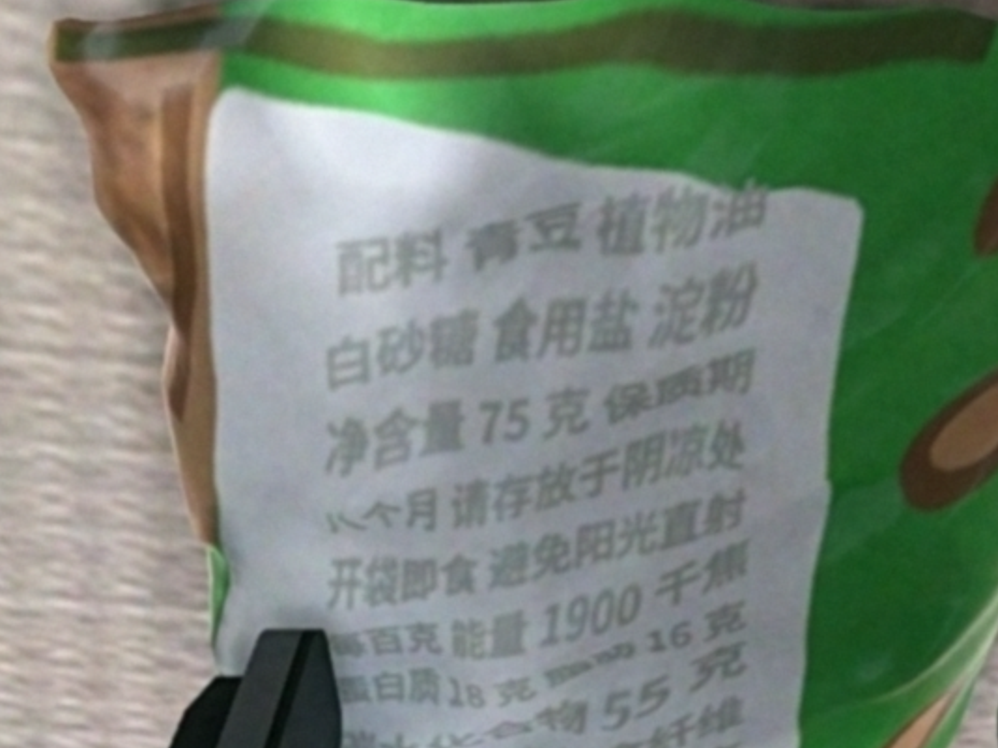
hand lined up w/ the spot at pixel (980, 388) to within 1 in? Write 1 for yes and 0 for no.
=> 0
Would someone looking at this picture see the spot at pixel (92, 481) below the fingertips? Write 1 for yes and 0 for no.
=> 0
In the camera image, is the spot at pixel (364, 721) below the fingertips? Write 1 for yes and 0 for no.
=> 1
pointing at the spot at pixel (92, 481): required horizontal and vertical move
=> 3 in left and 0 in up
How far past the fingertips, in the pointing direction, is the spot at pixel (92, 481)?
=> roughly 1 in
